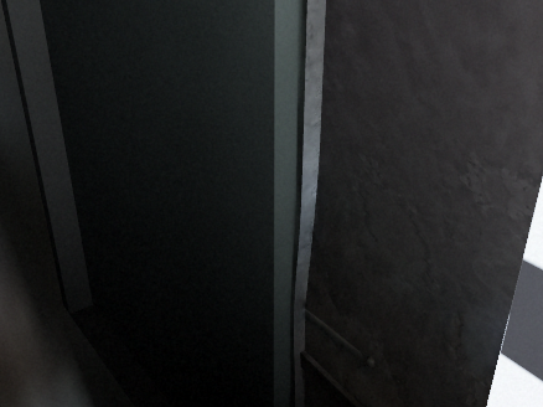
Query: How much distance separates the camera from the surface at (122,52)?
(A) 124 cm
(B) 409 cm
(C) 68 cm
(D) 225 cm
Result: D
Query: How far does the camera sit from the surface at (242,349)?
(A) 358 cm
(B) 211 cm
(C) 124 cm
Result: B
Query: How far back from the lens is the surface at (161,178)?
(A) 2035 cm
(B) 979 cm
(C) 227 cm
(D) 471 cm
Result: C
Query: Give me the range from the camera to the surface at (232,216).
(A) 392 cm
(B) 190 cm
Result: B
Query: camera to the surface at (146,68) distance pls
(A) 128 cm
(B) 78 cm
(C) 211 cm
(D) 349 cm
Result: C
Query: how far away is the surface at (149,107) from the camera in this shot
(A) 219 cm
(B) 114 cm
(C) 418 cm
Result: A
